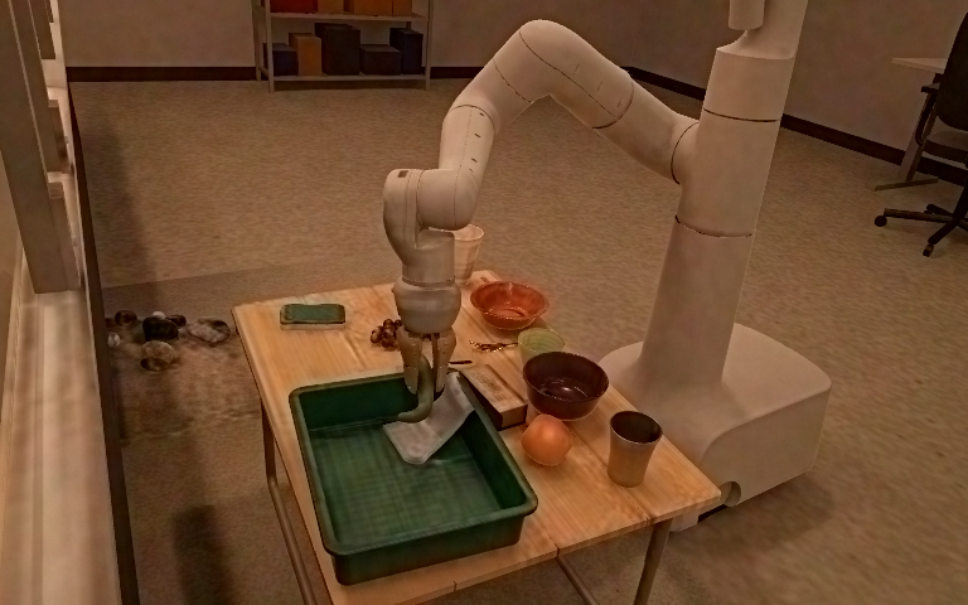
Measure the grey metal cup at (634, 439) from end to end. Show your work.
Physical span: about 11.3 cm
Edge pixels: (631, 487), (637, 410)
Span in the image = sqrt((637 - 631)^2 + (487 - 410)^2) = 77 px
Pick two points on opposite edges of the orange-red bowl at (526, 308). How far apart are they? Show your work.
Physical span: about 15.7 cm
Edge pixels: (472, 305), (549, 305)
Span in the image = 549 - 472 = 77 px
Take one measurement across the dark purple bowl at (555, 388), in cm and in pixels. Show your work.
Physical span: about 13.8 cm
Edge pixels: (525, 386), (608, 386)
Span in the image = 608 - 525 = 83 px
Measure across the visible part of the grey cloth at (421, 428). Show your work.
Physical span: about 12.9 cm
Edge pixels: (397, 449), (464, 395)
Span in the image = sqrt((464 - 397)^2 + (449 - 395)^2) = 86 px
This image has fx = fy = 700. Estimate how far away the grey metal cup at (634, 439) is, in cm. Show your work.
Distance from the camera = focal length * physical span / span in the image = 700 * 11.3 / 77 = 102.7 cm
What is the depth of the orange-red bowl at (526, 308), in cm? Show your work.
Distance from the camera = focal length * physical span / span in the image = 700 * 15.7 / 77 = 142.7 cm
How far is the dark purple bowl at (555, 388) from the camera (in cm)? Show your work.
Distance from the camera = focal length * physical span / span in the image = 700 * 13.8 / 83 = 116.4 cm
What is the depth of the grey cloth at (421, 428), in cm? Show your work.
Distance from the camera = focal length * physical span / span in the image = 700 * 12.9 / 86 = 105.0 cm
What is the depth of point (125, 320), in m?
2.102
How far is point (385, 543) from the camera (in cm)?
80.5
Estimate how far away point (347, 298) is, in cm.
147.8
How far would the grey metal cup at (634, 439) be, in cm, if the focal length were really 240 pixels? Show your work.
Distance from the camera = focal length * physical span / span in the image = 240 * 11.3 / 77 = 35.2 cm
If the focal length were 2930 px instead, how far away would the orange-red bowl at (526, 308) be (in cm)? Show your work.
Distance from the camera = focal length * physical span / span in the image = 2930 * 15.7 / 77 = 597.4 cm
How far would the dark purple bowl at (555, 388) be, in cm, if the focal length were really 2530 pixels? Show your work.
Distance from the camera = focal length * physical span / span in the image = 2530 * 13.8 / 83 = 420.7 cm
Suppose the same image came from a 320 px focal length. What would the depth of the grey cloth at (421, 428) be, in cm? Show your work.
Distance from the camera = focal length * physical span / span in the image = 320 * 12.9 / 86 = 48.0 cm
